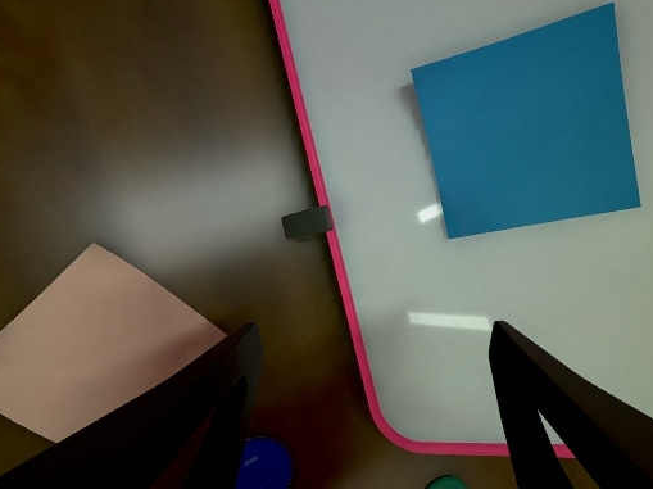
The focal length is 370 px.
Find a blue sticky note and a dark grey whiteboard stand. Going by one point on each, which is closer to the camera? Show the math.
Blue sticky note: at (513, 135), depth ~ 15.6 cm
Dark grey whiteboard stand: at (317, 223), depth ~ 17.6 cm
Depths: 15.6 < 17.6
Answer: blue sticky note
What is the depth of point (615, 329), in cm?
15.6
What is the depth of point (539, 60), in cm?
14.6
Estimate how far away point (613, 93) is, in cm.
14.1
